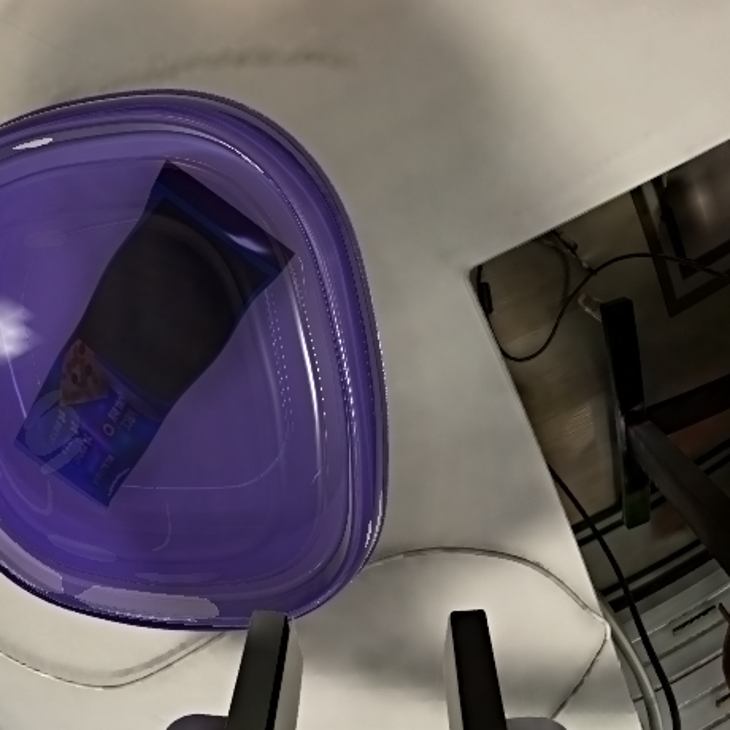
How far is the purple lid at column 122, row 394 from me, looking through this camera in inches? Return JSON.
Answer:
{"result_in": 5.4}
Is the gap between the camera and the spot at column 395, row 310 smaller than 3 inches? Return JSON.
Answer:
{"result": false}
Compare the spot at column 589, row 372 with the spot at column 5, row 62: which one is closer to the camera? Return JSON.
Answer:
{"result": "spot at column 5, row 62"}
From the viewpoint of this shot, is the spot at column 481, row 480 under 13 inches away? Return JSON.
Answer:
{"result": true}
